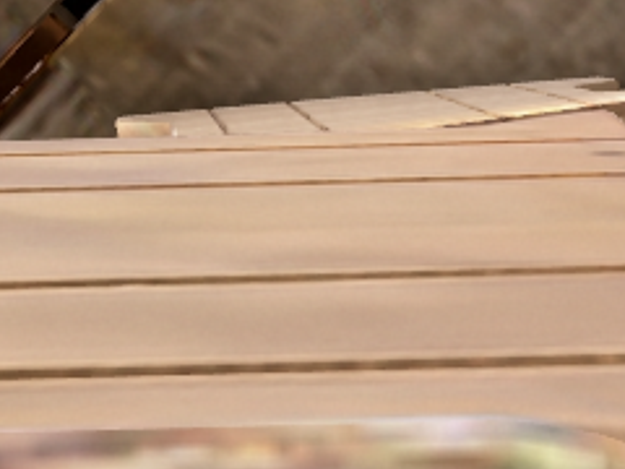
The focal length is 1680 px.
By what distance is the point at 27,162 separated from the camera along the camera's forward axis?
14.3 cm

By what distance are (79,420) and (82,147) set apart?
83mm

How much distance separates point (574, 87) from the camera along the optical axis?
1.224ft

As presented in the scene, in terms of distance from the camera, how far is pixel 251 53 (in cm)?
38.8

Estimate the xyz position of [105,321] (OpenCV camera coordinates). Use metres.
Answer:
(-0.011, 0.005, 0.087)

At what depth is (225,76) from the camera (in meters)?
0.389

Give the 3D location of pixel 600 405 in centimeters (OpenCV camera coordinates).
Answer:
(1.2, 0.7, 7.3)

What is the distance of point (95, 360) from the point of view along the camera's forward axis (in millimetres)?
80

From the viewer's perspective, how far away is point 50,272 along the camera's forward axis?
0.100 m

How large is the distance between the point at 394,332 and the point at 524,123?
0.260 feet

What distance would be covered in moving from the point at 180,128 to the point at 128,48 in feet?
0.120

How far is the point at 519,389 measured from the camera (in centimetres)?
7.5

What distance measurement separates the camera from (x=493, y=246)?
0.346 feet

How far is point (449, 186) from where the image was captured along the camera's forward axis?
0.127 m

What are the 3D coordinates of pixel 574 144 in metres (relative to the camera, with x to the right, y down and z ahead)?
(0.022, -0.008, 0.147)
